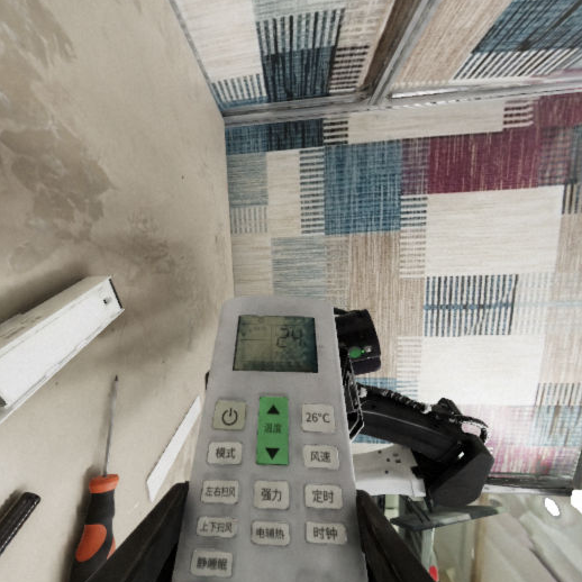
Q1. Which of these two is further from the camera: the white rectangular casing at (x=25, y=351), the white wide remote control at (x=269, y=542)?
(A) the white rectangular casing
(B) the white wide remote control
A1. (A)

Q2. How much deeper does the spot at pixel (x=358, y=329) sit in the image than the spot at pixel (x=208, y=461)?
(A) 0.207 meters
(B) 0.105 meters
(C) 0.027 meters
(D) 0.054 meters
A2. (A)

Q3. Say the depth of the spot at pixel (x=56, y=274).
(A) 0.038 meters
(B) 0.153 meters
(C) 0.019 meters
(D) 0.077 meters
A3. (B)

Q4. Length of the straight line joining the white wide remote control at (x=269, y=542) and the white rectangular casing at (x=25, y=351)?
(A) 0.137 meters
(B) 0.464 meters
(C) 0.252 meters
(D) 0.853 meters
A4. (A)

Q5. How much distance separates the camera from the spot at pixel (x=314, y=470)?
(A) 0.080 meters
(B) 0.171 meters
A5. (A)

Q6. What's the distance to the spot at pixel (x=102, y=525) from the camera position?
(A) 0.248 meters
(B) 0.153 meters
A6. (B)

